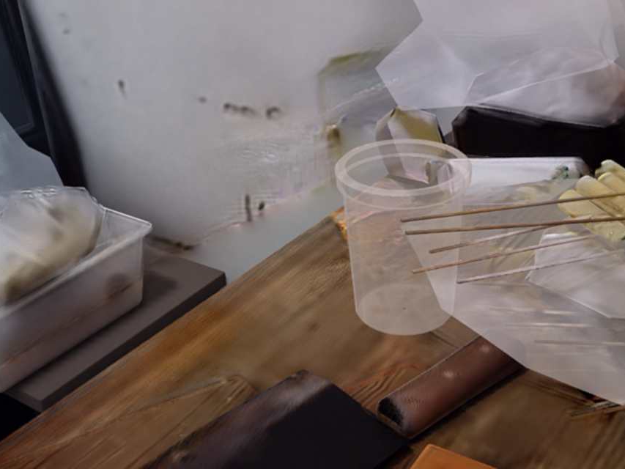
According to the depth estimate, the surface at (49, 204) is 1192 mm from the camera.
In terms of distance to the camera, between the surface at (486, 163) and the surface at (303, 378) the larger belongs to the surface at (486, 163).
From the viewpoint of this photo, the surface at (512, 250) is 572 mm away.
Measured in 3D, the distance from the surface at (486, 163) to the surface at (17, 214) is 682 mm.
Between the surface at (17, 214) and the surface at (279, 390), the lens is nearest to the surface at (279, 390).
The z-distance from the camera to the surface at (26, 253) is 1089 mm.
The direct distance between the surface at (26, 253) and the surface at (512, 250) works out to 722 mm.
